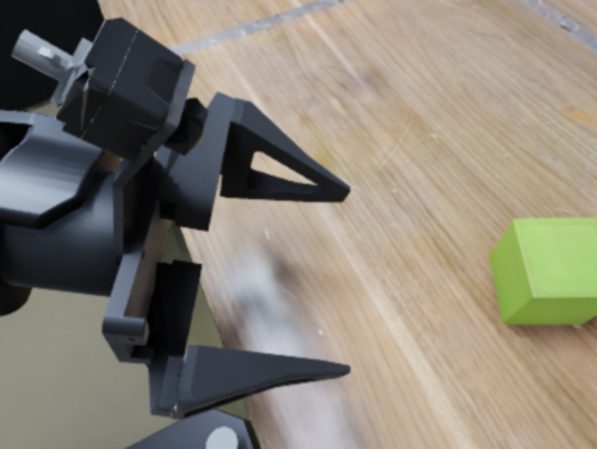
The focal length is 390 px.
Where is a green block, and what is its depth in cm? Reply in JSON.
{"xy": [544, 258], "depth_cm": 23.8}
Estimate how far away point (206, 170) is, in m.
0.173
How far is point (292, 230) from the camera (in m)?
0.318
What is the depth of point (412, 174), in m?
0.342
